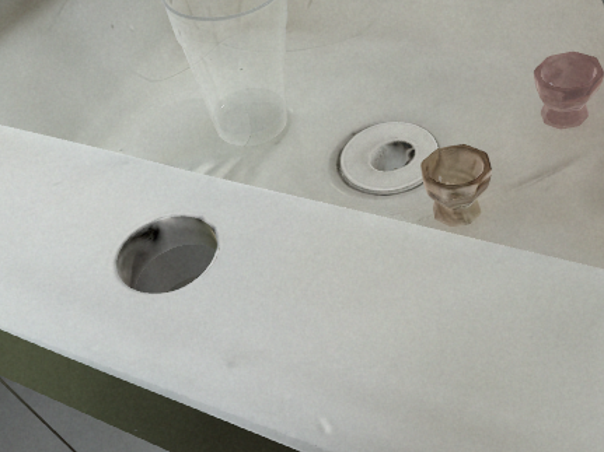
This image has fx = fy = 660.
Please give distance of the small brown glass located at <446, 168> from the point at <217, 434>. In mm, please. Somewhere around 201 mm.
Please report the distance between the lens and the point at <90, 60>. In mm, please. Maybe 454 mm.
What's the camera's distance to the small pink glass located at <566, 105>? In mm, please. It's about 365 mm away.
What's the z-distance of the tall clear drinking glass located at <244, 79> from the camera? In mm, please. It's roughly 380 mm from the lens.
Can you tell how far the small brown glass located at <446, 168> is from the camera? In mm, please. Its depth is about 352 mm.
